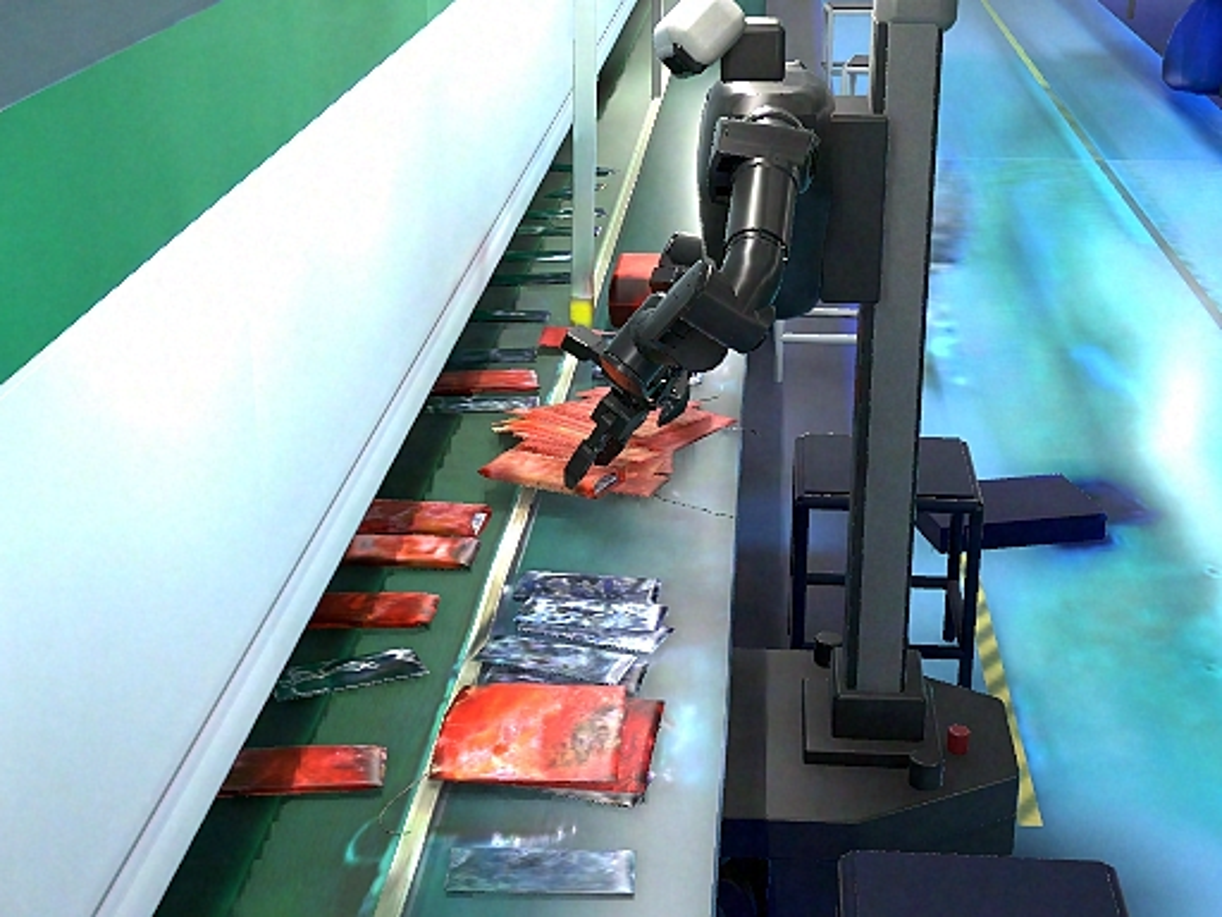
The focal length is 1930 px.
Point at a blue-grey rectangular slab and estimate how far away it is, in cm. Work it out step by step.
Pixel: (500, 877)
Opposite edges: (448, 870), (634, 870)
Span in pixels = 634 - 448 = 186 px
Actual span ≈ 19.2 cm
Depth = focal length * actual span / span in pixels = 1930 * 19.2 / 186 = 199.2 cm
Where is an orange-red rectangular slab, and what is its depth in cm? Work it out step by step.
Pixel: (480, 722)
Opposite edges: (439, 731), (622, 734)
Span in pixels = sqrt((622 - 439)^2 + (734 - 731)^2) = 183 px
Actual span ≈ 21.2 cm
Depth = focal length * actual span / span in pixels = 1930 * 21.2 / 183 = 223.6 cm
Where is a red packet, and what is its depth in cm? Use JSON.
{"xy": [294, 770], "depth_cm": 216.6}
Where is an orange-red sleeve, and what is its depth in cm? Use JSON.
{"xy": [533, 471], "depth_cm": 291.4}
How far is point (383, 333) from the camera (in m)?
1.907
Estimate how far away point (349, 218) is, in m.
1.741
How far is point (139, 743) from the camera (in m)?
1.188
